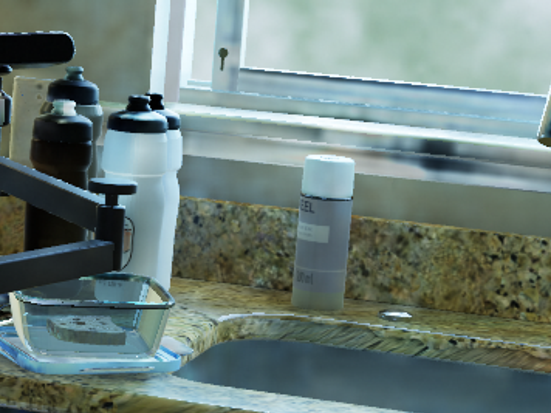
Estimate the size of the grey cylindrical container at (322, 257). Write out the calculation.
Physical size ≈ 18.0 cm
Edge pixels: (316, 310), (330, 156)
Size in pixels = √((330 - 316)² + (310 - 156)²) = 155 px
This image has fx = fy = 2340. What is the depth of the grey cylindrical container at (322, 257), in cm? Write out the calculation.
Distance = focal length × physical size / size in pixels = 2340 × 18.0 / 155 = 271.7 cm
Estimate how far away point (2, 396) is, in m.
2.270
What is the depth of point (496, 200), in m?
2.741
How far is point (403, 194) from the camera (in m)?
2.776
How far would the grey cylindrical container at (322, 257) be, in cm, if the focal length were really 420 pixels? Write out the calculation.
Distance = focal length × physical size / size in pixels = 420 × 18.0 / 155 = 48.8 cm
